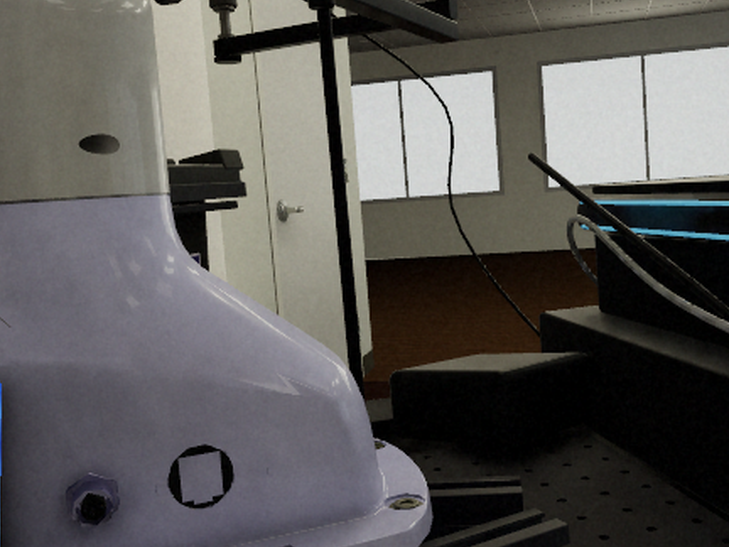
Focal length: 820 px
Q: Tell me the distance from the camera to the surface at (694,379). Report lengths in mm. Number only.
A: 449
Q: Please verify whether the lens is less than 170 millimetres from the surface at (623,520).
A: No
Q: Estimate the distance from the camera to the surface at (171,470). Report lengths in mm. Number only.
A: 301
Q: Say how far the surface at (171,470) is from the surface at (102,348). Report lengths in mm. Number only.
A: 50
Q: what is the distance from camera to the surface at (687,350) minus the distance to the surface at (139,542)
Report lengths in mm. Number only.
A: 190
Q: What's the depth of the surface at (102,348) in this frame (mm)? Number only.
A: 294
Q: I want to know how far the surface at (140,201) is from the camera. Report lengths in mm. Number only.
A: 320
